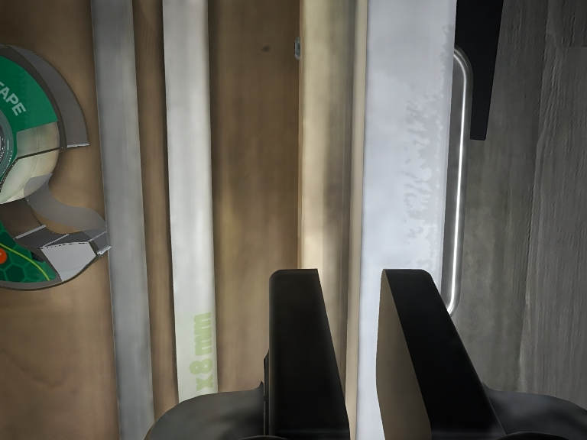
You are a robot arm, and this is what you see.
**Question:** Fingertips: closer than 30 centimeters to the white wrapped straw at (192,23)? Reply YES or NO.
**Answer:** YES.

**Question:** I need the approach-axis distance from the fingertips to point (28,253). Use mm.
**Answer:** ~110 millimeters.

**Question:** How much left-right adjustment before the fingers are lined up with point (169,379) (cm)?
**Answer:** Left 6.3 centimeters.

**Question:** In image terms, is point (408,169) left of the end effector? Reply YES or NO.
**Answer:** NO.

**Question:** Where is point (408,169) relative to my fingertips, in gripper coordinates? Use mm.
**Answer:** Right 17 millimeters, then up 15 millimeters, then forward 40 millimeters.

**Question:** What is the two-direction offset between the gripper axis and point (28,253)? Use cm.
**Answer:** Left 10.7 centimeters, then down 3.4 centimeters.

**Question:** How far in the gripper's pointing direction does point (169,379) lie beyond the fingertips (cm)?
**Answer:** ~12.4 centimeters.

